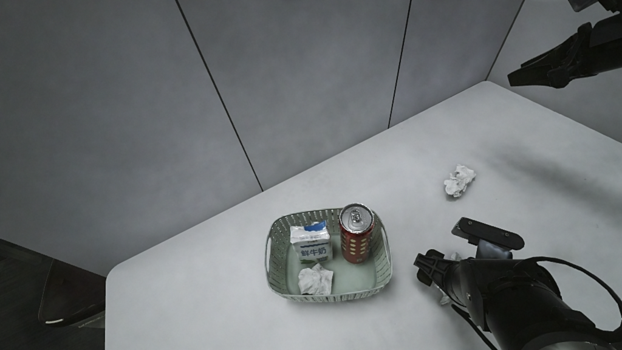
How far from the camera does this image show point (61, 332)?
1203 millimetres

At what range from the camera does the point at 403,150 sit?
0.669 m

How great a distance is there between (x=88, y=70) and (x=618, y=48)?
653 millimetres

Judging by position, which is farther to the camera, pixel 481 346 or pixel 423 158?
pixel 423 158

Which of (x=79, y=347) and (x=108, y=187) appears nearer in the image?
(x=108, y=187)

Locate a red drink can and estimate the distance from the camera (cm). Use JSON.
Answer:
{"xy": [358, 229], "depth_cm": 38.7}

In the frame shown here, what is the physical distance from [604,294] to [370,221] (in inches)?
16.66

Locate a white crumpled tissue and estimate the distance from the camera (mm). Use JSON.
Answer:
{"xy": [319, 277], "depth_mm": 468}

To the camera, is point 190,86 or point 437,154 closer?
point 190,86

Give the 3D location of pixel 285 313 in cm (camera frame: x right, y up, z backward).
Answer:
(-4.8, -25.9, -46.1)

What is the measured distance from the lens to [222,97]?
0.424m

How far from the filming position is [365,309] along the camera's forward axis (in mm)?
449

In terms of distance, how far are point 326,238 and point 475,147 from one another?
0.493m

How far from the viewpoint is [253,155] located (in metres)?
0.545

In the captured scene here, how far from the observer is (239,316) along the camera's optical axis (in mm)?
468

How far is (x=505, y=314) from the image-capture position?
7.12 inches

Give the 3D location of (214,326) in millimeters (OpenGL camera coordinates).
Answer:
(-182, -284, -463)

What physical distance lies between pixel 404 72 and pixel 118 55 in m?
0.563

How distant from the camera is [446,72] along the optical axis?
68.2 centimetres
